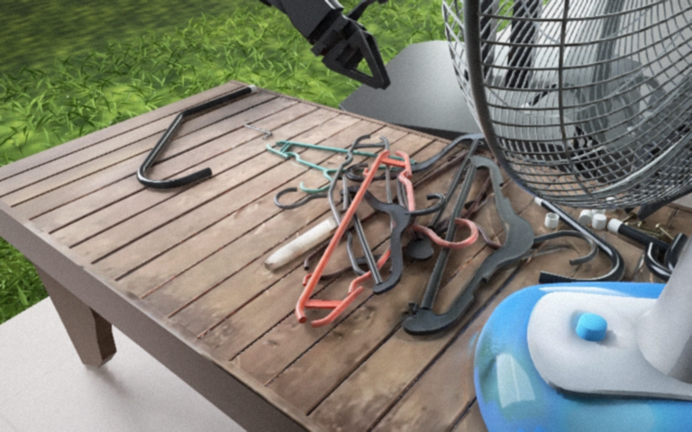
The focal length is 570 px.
[request] Is the dark blue hanger at 421,166 less than 38 centimeters away from where the picture was taken? Yes or no?
[reply] No.
[request] distance from the thick dark grey hanger at 431,321 to the coral hanger at 351,296, in cm? Digits only.
[reply] 8.0
[request] Along the viewing direction, how far away is the long bent black tube at 182,183, in cm? Digits only.
[reply] 79.2
[request] What's the camera depth reading for the coral hanger at 351,296, in cm? Digits only.
[reply] 56.0
[request] Which is more close to camera, the spot at pixel 27,154 or the spot at pixel 617,293?
[reply] spot at pixel 617,293
[request] Does the camera see the thick dark grey hanger at 431,321 from a shorter distance than the spot at pixel 494,16? Yes or no?
[reply] No.
[request] Where along the depth axis is the spot at pixel 642,301, counting from the camera, in cm? Digits only.
[reply] 46.9
[request] What's the depth of the spot at pixel 531,382 in this frame, in cm? Digits only.
[reply] 42.4
